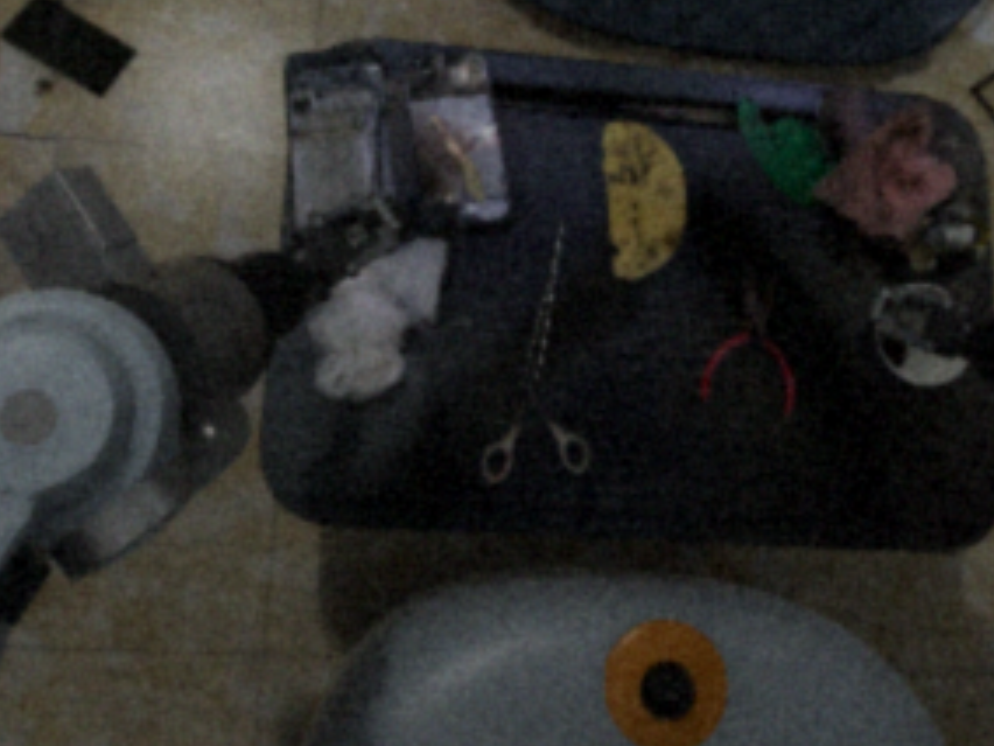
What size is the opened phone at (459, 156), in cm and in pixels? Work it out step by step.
Physical span ≈ 15.1 cm
Opposite edges: (442, 52), (471, 227)
Apparent span = √((471 - 442)² + (227 - 52)²) = 177 px
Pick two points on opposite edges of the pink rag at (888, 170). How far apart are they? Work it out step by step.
Physical span ≈ 10.4 cm
Opposite edges: (836, 166), (955, 176)
Apparent span = √((955 - 836)² + (176 - 166)²) = 119 px
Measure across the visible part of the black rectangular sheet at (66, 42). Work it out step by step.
Physical span ≈ 12.1 cm
Opposite edges: (20, 14), (118, 74)
Apparent span = √((118 - 20)² + (74 - 14)²) = 115 px
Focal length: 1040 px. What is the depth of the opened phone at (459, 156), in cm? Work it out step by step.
Distance = focal length × physical span / apparent span = 1040 × 15.1 / 177 = 88.7 cm
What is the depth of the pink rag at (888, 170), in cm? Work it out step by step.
Distance = focal length × physical span / apparent span = 1040 × 10.4 / 119 = 90.9 cm
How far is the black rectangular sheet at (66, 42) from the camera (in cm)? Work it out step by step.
Distance = focal length × physical span / apparent span = 1040 × 12.1 / 115 = 109.4 cm
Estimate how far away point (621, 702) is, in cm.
77.7
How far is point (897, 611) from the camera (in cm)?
110.0
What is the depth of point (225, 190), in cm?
109.8
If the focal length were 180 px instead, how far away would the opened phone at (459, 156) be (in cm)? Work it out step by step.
Distance = focal length × physical span / apparent span = 180 × 15.1 / 177 = 15.4 cm
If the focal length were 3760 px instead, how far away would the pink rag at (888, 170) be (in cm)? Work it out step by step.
Distance = focal length × physical span / apparent span = 3760 × 10.4 / 119 = 328.6 cm
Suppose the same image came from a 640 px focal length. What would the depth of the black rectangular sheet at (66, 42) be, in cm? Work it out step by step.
Distance = focal length × physical span / apparent span = 640 × 12.1 / 115 = 67.3 cm
